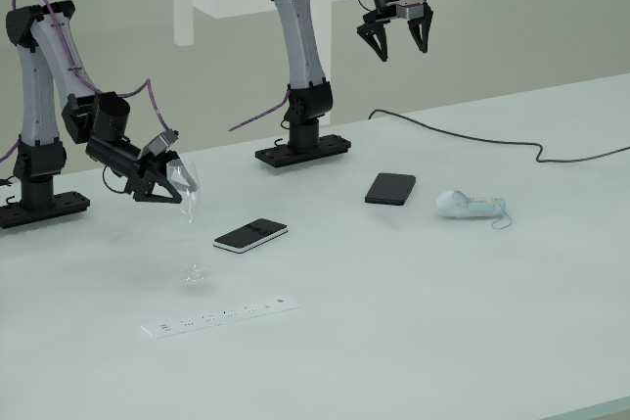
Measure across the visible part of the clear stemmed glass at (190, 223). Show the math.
True size: about 22.2 cm
Endpoints: (183, 157), (197, 280)
Size in the image = sqrt((197 - 183)^2 + (280 - 157)^2) = 124 px
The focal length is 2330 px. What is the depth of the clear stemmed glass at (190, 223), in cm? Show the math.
Depth = focal length * true size / size in the image = 2330 * 22.2 / 124 = 417.1 cm
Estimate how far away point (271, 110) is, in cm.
471.9
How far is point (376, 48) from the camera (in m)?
4.542
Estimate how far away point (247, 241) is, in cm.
441.3
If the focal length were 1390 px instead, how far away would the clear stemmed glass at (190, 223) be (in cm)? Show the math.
Depth = focal length * true size / size in the image = 1390 * 22.2 / 124 = 248.9 cm
